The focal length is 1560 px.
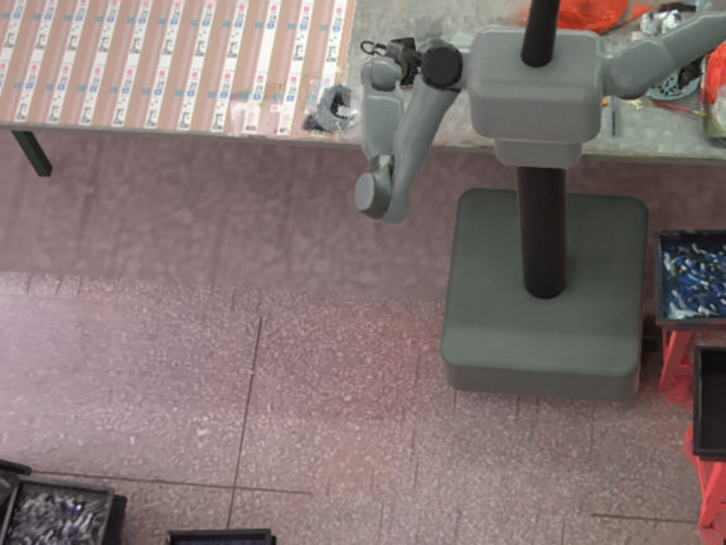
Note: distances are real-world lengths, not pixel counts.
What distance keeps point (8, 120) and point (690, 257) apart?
1940 millimetres

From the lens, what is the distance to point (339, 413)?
4.690 meters

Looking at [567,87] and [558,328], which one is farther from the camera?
[558,328]

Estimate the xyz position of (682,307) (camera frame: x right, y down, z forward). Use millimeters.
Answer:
(857, 93, 4160)

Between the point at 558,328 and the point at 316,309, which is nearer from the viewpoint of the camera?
the point at 558,328

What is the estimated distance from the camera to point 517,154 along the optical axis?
375.8cm

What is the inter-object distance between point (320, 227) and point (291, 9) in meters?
0.796

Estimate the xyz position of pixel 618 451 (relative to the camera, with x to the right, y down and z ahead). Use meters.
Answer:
(0.744, 0.520, 4.524)

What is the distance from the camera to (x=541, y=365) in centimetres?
438.0

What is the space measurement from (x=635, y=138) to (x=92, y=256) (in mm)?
1861

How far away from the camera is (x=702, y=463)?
431.1 cm

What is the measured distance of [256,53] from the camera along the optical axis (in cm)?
440.5

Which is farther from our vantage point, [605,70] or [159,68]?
[159,68]

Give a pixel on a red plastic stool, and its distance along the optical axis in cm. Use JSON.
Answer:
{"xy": [672, 362], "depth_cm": 442.3}

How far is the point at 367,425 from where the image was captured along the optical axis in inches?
183.49

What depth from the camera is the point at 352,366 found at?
4.749 metres

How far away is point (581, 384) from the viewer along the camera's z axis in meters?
4.414

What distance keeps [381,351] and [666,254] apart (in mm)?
981
